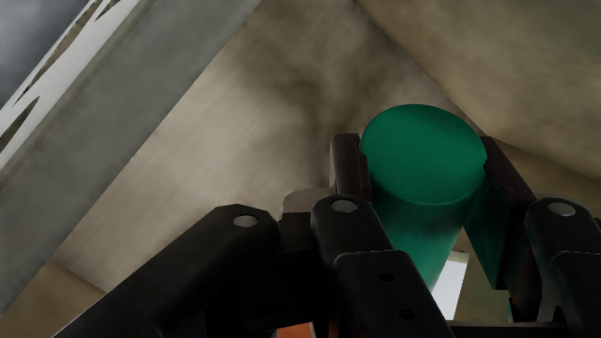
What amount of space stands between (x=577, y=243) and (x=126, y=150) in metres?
0.08

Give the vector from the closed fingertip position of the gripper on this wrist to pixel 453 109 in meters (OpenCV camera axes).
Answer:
(0.026, -0.021, 0.060)

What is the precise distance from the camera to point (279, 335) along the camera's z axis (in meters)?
0.19

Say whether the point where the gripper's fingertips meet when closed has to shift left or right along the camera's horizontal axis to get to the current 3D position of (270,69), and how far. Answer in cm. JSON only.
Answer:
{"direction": "left", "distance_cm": 3.7}

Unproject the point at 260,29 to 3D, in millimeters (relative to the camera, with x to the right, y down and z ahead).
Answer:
(-12, -43, 201)

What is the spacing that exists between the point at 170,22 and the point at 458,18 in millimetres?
100

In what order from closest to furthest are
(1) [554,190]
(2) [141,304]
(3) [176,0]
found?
(3) [176,0]
(2) [141,304]
(1) [554,190]

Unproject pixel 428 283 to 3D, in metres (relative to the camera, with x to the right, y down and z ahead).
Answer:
(0.034, 0.031, 0.177)

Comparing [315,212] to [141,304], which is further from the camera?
[315,212]

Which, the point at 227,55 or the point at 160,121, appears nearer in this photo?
the point at 160,121

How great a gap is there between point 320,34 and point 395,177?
0.254 feet

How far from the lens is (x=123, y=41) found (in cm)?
6.7

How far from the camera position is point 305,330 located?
0.640ft

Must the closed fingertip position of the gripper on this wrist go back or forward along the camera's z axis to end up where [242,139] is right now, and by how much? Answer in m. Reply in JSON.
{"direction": "forward", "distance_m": 0.040}

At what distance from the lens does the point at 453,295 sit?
0.886 ft

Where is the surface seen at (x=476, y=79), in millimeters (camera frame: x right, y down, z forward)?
(49, -25, 185)

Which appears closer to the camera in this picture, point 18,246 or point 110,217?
point 18,246

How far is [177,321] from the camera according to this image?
0.10 meters

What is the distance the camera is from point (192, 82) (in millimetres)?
70

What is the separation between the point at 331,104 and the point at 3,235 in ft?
0.51

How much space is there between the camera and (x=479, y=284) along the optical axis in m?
0.20

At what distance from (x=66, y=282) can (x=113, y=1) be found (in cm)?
10.6

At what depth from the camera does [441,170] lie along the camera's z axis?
148 millimetres

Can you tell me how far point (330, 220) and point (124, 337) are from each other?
44 mm

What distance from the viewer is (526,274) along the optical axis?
128 millimetres

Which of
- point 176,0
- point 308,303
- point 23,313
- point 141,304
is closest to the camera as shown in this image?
point 176,0

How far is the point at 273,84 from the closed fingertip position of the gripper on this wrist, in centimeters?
5.9
